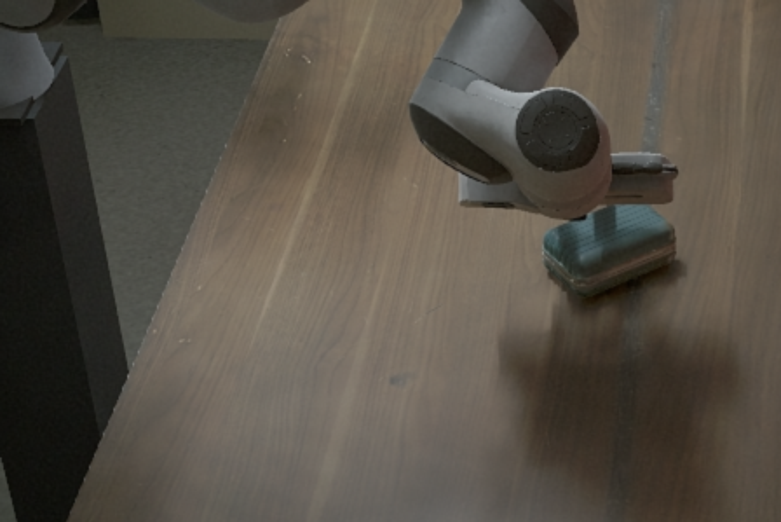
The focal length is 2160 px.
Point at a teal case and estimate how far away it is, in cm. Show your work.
Pixel: (597, 266)
Endpoints: (550, 270), (669, 223)
Span in pixels = √((669 − 550)² + (270 − 223)²) = 128 px
True span ≈ 12.6 cm
Distance = focal length × true span ÷ span in pixels = 2160 × 12.6 ÷ 128 = 212.6 cm
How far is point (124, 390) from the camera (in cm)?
205.5
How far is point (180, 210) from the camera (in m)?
3.85
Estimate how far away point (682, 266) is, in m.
2.16
